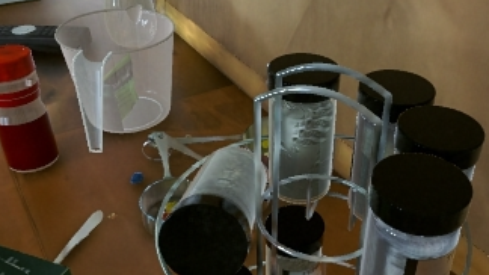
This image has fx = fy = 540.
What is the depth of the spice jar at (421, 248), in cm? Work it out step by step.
Real size ≈ 4.2 cm
Edge pixels: (363, 242), (455, 253)
Apparent size = √((455 − 363)² + (253 − 242)²) = 93 px
Distance = focal length × real size ÷ apparent size = 540 × 4.2 ÷ 93 = 24.4 cm
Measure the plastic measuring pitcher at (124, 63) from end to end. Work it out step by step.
Real size ≈ 16.6 cm
Edge pixels: (108, 9), (144, 129)
Apparent size = √((144 − 108)² + (129 − 9)²) = 125 px
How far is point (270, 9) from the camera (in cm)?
65.3
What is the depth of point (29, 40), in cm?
82.3
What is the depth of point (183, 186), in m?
0.559
